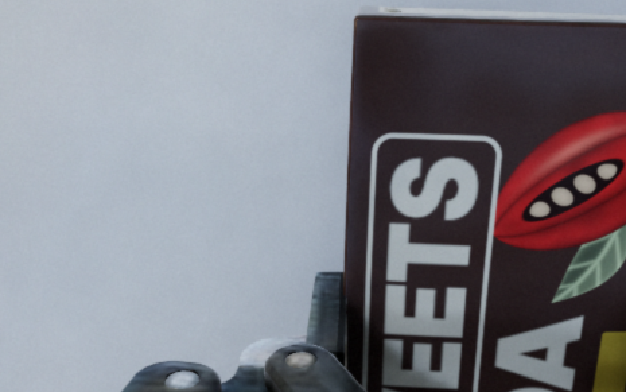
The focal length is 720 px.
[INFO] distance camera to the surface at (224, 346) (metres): 0.235
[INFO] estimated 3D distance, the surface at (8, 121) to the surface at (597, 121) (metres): 0.166
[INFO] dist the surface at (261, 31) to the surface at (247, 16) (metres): 0.006
